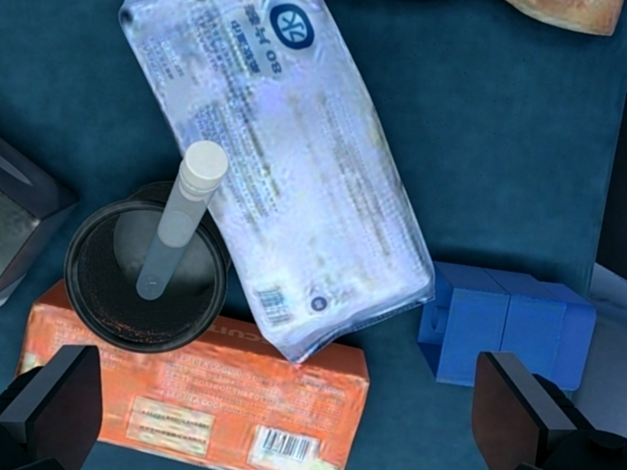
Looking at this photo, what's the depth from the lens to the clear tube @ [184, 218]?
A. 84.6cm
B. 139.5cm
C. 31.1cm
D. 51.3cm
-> C. 31.1cm
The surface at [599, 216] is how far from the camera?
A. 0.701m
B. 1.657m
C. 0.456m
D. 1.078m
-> C. 0.456m
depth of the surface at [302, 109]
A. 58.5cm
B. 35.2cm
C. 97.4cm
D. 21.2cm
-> B. 35.2cm
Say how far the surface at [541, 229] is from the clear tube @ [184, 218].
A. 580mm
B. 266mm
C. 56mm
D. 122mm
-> B. 266mm
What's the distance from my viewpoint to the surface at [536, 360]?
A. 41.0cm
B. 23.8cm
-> A. 41.0cm
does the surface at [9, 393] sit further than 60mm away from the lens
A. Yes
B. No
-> A. Yes
